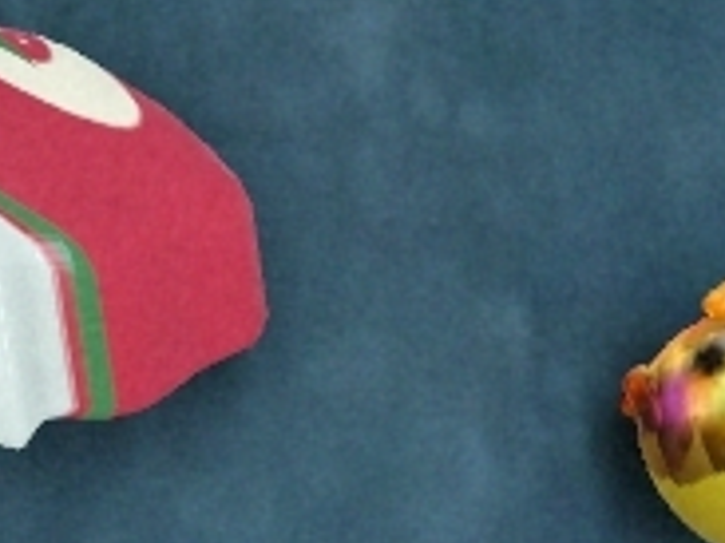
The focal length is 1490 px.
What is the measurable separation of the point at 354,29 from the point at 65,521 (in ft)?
0.294

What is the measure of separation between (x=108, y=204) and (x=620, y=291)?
8.8 centimetres

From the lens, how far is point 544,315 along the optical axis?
0.735ft

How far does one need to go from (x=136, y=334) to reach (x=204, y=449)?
3.6 cm

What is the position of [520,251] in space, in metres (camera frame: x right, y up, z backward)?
(0.023, 0.003, -0.227)

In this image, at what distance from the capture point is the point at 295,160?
22.3cm

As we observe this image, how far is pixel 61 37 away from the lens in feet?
0.722

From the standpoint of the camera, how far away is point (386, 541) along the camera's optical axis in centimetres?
20.5

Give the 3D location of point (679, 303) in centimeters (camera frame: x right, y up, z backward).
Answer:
(4.7, -0.5, -23.1)

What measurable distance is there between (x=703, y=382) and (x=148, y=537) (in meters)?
0.075

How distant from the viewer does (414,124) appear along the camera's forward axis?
9.07 inches

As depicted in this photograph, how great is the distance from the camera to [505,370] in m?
0.219

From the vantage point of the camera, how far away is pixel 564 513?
0.214 meters

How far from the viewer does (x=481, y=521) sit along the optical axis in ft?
0.688

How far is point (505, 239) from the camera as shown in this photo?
0.227 m

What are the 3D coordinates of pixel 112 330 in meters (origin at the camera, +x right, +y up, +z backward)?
(-0.028, -0.007, -0.168)

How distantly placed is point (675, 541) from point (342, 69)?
8.4 cm
